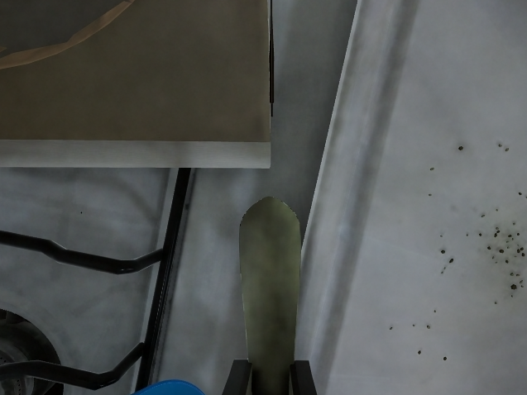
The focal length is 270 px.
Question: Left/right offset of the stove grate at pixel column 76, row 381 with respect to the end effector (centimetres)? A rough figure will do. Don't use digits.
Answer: left nine centimetres

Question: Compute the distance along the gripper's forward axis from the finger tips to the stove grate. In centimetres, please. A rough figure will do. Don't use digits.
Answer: three centimetres

